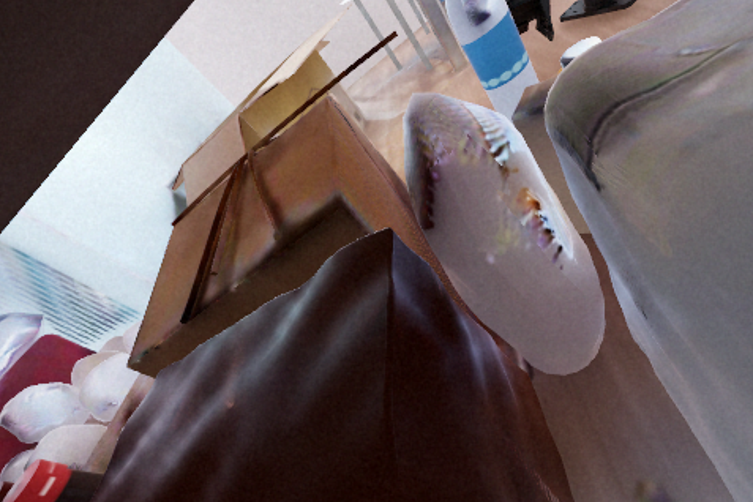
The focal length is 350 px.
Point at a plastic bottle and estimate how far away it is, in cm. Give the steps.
Position in the image: (479, 35)
Opposite edges: (456, 35), (509, 12)
Span in the image = sqrt((509 - 456)^2 + (35 - 12)^2) = 58 px
Actual span ≈ 9.0 cm
Distance from the camera = focal length * actual span / span in the image = 350 * 9.0 / 58 = 54.3 cm
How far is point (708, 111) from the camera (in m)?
0.112
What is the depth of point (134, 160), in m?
1.083
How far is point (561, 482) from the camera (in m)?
0.299
